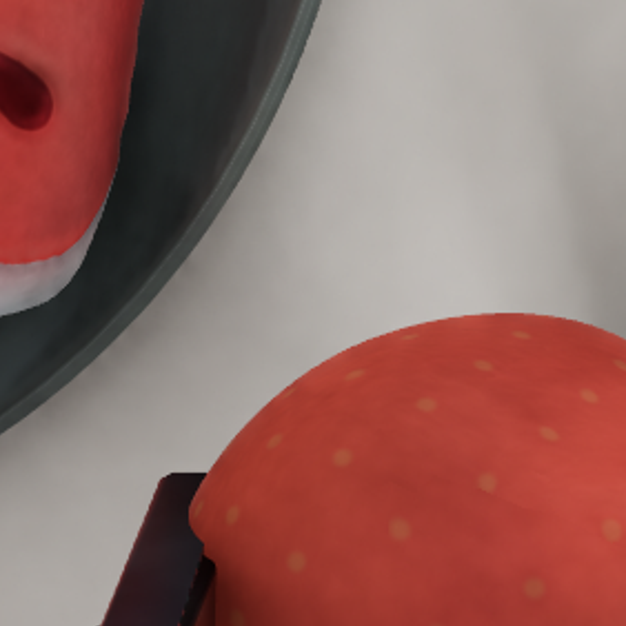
From the look of it, pixel column 513, row 407 is 13 centimeters from the camera.
Going straight from pixel column 338, row 38 to pixel column 596, row 65 covers 4 centimeters.
In camera coordinates, pixel column 12, row 345 has a depth of 25 centimeters.
The distance from the camera to pixel column 112, row 134 is 23 centimeters.
